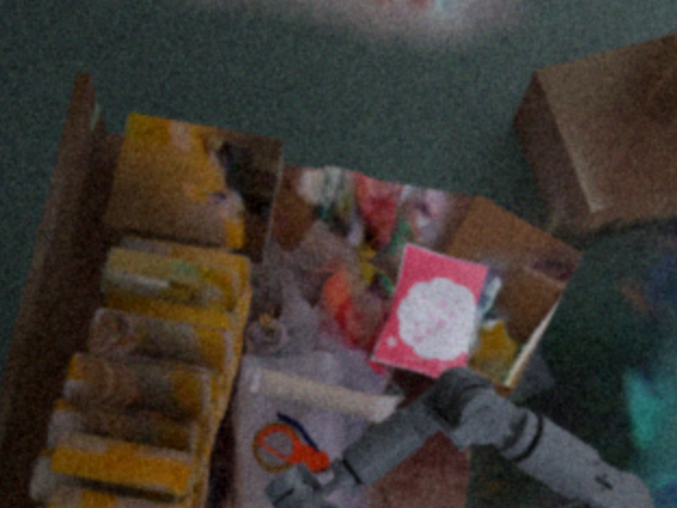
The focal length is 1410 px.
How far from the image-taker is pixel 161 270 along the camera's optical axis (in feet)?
8.777

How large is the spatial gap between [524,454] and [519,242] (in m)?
0.694

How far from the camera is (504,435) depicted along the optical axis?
2319 mm

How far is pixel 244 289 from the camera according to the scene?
9.154 ft

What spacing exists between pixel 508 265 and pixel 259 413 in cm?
59.0

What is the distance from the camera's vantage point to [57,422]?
2.526 metres

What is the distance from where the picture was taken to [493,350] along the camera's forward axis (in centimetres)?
285.1

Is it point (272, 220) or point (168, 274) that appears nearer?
point (168, 274)

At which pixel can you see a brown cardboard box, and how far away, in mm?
[534,257], 2904 mm

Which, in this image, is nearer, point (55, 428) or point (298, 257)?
point (55, 428)

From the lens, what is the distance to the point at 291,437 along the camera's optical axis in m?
2.824

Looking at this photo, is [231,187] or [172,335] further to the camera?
[231,187]

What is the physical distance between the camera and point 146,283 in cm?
266.9

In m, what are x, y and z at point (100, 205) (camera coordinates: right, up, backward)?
(-0.514, 0.107, -3.137)

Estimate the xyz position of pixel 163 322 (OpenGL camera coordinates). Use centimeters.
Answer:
(-31.3, -12.3, -259.9)

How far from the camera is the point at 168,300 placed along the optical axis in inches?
105.60

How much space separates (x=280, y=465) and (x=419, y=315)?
400mm

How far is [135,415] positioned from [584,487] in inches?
31.47
